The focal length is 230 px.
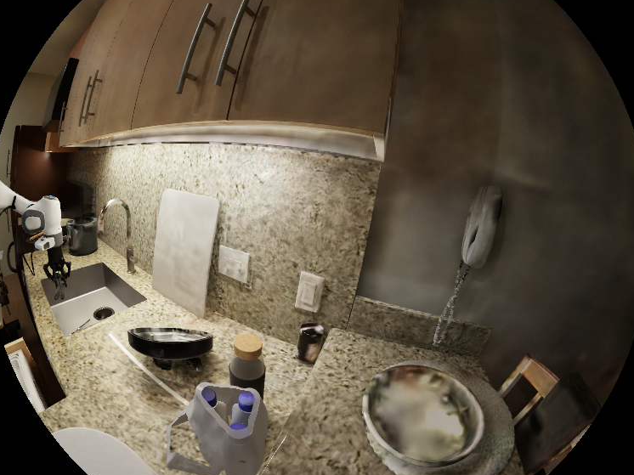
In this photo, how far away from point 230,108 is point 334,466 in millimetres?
580

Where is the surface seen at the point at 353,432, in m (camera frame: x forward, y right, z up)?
(0.301, 0.065, -0.346)

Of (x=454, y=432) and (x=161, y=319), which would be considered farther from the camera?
(x=161, y=319)

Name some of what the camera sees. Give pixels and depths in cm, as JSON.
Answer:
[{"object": "plate", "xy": [437, 411], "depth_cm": 33.4}, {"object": "dark grey cylindrical pot", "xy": [80, 234], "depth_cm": 74.7}, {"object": "cutting board", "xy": [182, 266], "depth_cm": 71.7}, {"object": "chair", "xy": [526, 365], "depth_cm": 36.6}]

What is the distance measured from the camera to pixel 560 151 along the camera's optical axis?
1.217 feet

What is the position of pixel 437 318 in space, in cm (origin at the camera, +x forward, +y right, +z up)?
(55.0, 33.3, -22.5)

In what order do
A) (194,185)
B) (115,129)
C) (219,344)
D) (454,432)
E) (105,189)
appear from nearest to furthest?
(454,432) → (115,129) → (219,344) → (194,185) → (105,189)

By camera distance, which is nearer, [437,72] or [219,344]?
[437,72]

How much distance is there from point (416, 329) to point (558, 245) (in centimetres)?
53.5

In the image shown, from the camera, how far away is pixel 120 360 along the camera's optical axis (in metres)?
0.39

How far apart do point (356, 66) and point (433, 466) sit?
59.1cm

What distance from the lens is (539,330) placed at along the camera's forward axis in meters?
0.47

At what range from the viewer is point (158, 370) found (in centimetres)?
42.6

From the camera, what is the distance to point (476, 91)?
16.99 inches

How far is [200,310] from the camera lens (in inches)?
27.56

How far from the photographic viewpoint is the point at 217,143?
67.3 cm

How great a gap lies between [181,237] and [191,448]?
65.4cm

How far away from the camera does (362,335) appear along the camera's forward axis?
2.034 feet
